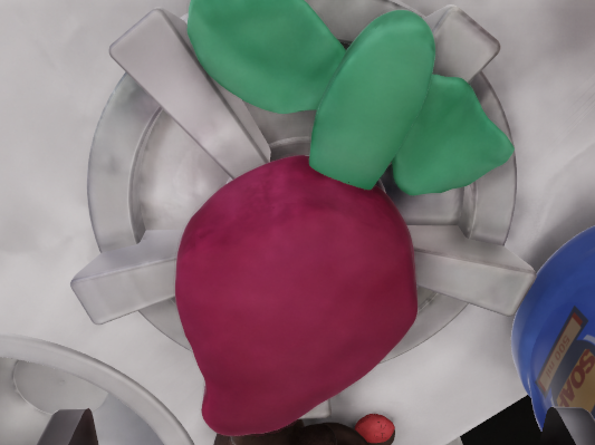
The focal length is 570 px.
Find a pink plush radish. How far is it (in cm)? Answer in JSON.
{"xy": [314, 313], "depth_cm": 13.1}
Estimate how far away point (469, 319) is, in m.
0.209
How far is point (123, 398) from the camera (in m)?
0.220
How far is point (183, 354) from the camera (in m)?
0.212
